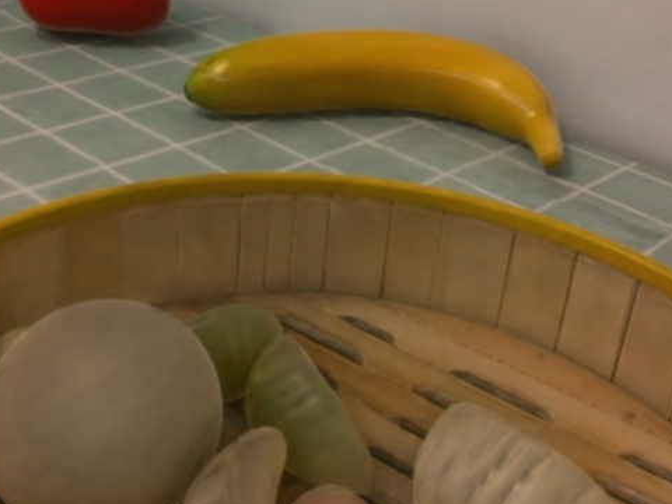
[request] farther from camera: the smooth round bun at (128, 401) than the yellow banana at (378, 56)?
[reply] nope
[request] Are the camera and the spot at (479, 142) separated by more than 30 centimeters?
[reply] yep
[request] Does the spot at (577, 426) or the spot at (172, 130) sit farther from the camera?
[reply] the spot at (172, 130)
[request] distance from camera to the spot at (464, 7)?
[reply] 52.3 centimeters
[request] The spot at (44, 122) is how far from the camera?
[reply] 46.1 centimeters
